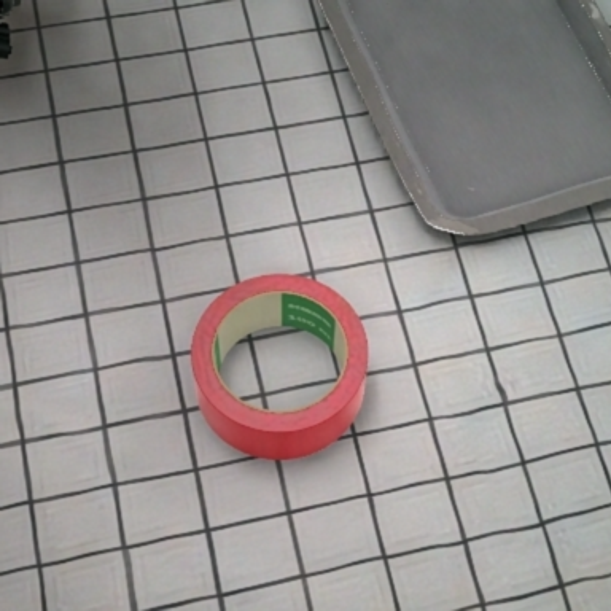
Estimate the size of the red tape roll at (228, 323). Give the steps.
True span ≈ 11.0 cm
Opposite edges: (279, 273), (279, 459)
Span in the image = 459 - 273 = 186 px
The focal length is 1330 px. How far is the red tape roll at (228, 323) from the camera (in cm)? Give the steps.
Distance from the camera = focal length × true span / span in the image = 1330 × 11.0 / 186 = 78.7 cm
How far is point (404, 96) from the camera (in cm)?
91.6
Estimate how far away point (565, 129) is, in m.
0.913
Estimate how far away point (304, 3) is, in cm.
95.1
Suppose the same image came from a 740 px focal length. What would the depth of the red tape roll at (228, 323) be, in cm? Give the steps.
Distance from the camera = focal length × true span / span in the image = 740 × 11.0 / 186 = 43.8 cm
